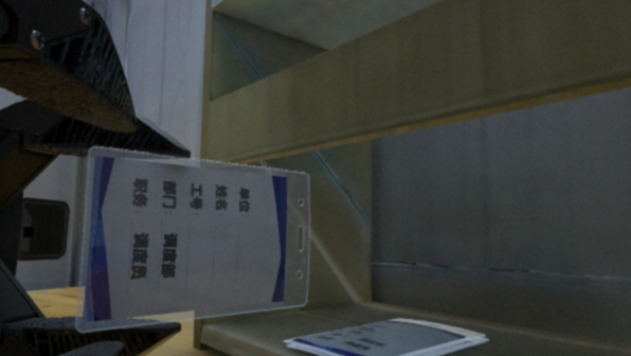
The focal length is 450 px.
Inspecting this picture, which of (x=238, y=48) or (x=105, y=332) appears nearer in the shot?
(x=105, y=332)

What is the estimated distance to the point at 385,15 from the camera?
0.38m

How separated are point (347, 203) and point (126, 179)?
0.29 metres

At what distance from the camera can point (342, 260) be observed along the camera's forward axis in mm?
448

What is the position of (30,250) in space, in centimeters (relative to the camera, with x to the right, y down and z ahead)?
(-21.1, 5.4, 32.6)

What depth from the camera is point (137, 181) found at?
191 millimetres

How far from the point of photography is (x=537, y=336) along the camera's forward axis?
31.8 centimetres

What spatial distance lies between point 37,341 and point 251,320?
0.627 ft

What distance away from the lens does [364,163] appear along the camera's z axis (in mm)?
481

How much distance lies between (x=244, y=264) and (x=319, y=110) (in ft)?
0.32

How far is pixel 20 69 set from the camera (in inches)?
4.80

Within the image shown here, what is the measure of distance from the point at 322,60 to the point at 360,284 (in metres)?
0.27

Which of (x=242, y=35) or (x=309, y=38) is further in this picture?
(x=309, y=38)

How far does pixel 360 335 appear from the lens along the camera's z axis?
289 mm

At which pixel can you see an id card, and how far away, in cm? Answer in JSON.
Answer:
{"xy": [251, 262], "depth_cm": 22.4}

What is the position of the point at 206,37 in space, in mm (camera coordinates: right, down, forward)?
(-93, -120, 380)

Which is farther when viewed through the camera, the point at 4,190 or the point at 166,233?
the point at 4,190

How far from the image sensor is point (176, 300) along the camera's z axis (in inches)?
7.79
